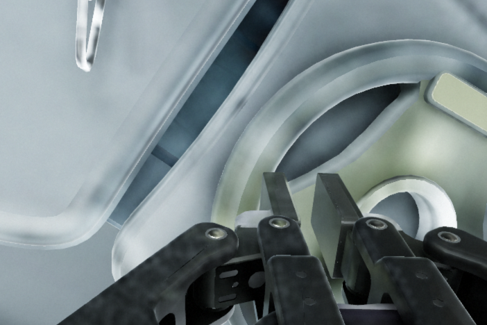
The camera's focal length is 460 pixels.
(1) Relative move from jaws to the silver spring barbell clip in millimeters? Tell me briefly.
Solution: Should be 78 mm to the left, 63 mm up and 42 mm forward.
(2) Align with the spot at (353, 76): left or right? Tell me briefly.
Solution: Right, no doubt.
(3) If the gripper moves 200 mm in the direction it points, is it still short of the spot at (285, 96), or not? Answer yes or no.
Solution: no
(4) Tell me the up/down offset of the spot at (353, 76) relative to the end effector's line of sight in the wrist image. (Unit: millimeters) Tell me briefly.
Solution: Looks like 31 mm up.
